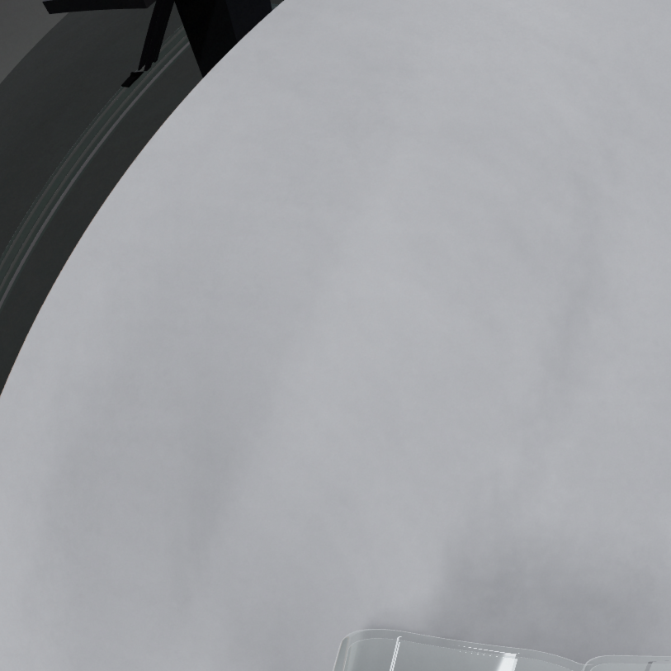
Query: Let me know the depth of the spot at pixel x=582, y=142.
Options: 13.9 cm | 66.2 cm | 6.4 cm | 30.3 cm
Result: 13.9 cm
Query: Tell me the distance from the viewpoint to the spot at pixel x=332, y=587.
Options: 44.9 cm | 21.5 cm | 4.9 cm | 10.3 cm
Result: 10.3 cm
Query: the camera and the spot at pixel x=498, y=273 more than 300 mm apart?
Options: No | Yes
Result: No
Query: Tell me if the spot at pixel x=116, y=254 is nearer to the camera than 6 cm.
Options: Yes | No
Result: No
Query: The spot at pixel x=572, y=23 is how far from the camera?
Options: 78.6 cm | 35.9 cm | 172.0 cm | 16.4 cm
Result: 16.4 cm
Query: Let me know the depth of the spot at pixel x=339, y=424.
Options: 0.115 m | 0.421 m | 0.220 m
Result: 0.115 m
